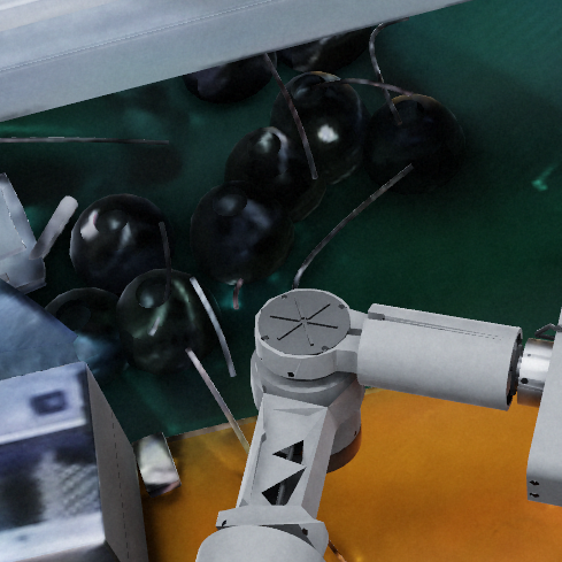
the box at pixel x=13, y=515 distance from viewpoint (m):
1.0
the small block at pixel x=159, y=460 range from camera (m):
1.2
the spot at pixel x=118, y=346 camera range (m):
1.2
